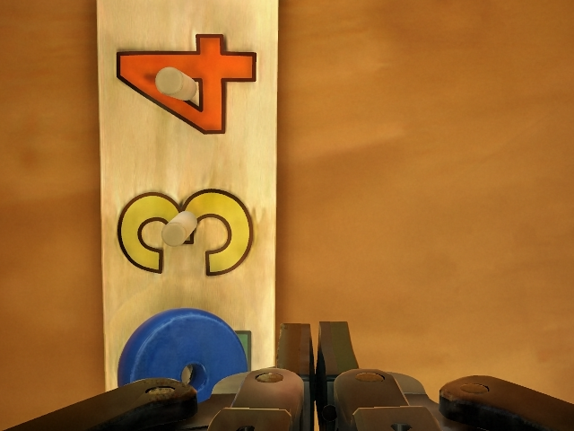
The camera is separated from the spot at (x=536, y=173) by 25.8cm.
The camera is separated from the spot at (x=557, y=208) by 25.9cm.
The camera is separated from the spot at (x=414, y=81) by 25.4cm.
